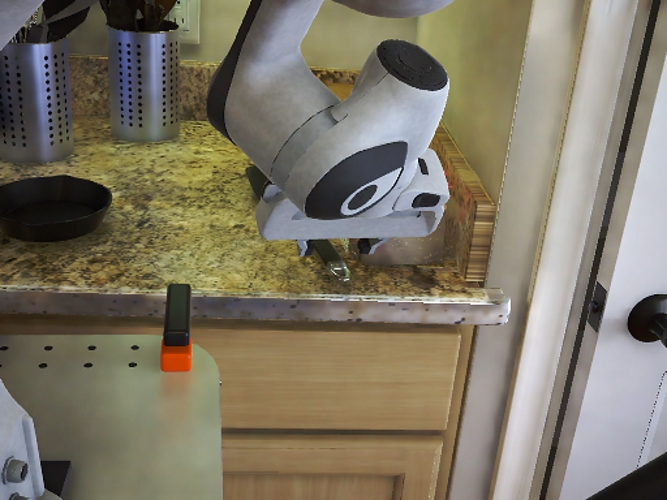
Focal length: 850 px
<question>Which one is more distant from the lens: the utensil holder located at (156, 51) or the small round black pan located at (29, 215)?
(1) the utensil holder
(2) the small round black pan</question>
<answer>1</answer>
<question>How far from the camera would you say the wide drawer located at (261, 391) is?
(1) 2.801m
(2) 1.713m
(3) 1.048m</question>
<answer>3</answer>
<question>Say how far the small round black pan located at (29, 215) is from the wide drawer located at (261, 391).
(1) 0.179m
(2) 0.791m
(3) 0.085m
(4) 0.377m</question>
<answer>4</answer>
<question>Is it the spot at pixel (242, 85) or the spot at pixel (172, 166) that's closer to the camera?
(1) the spot at pixel (242, 85)
(2) the spot at pixel (172, 166)</question>
<answer>1</answer>
<question>The spot at pixel (117, 97) and the spot at pixel (645, 149): which of them is farther from the lens?
(1) the spot at pixel (645, 149)
(2) the spot at pixel (117, 97)</question>
<answer>2</answer>
